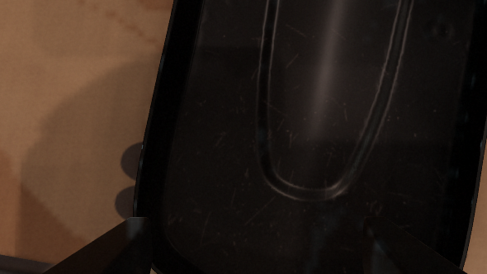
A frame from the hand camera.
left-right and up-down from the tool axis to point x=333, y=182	Right 3.2 cm; down 5.3 cm
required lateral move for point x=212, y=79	Left
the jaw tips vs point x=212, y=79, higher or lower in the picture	Lower
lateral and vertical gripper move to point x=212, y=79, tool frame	Left 2.4 cm; down 1.1 cm
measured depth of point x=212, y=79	27.3 cm
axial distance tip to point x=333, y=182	13.3 cm
